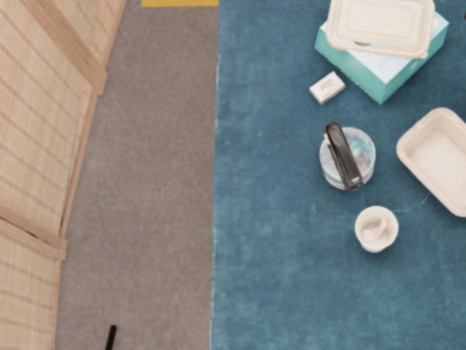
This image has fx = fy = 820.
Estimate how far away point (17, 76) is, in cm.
184.8
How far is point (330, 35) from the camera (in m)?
1.460
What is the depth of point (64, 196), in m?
2.209
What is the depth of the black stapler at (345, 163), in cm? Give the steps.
Actual size: about 12.1 cm
Endpoints: (329, 123), (356, 189)
Size in the image = sqrt((356 - 329)^2 + (189 - 123)^2) = 71 px
Distance = focal length * actual size / size in the image = 820 * 12.1 / 71 = 139.7 cm
